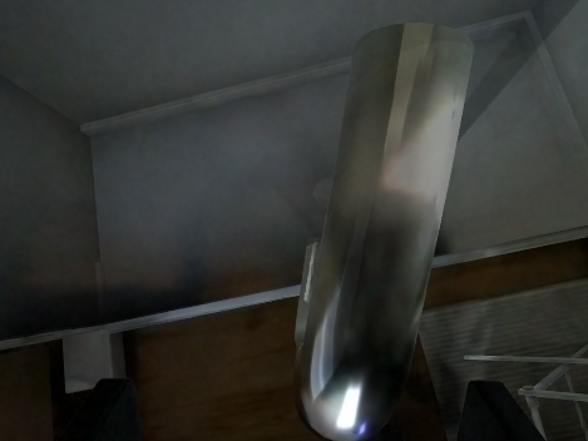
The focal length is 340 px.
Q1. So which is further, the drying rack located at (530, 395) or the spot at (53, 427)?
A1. The spot at (53, 427)

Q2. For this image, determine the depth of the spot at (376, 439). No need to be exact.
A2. 1.06 m

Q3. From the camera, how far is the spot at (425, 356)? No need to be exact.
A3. 1.08 m

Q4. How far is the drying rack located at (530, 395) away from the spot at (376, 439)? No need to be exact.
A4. 0.52 m

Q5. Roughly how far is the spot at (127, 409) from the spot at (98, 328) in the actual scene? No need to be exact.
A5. 1.18 m

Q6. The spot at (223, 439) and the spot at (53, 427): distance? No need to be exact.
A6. 0.60 m

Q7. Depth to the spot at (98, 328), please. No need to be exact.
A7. 1.06 m

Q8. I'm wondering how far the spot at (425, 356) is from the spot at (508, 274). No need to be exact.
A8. 0.37 m

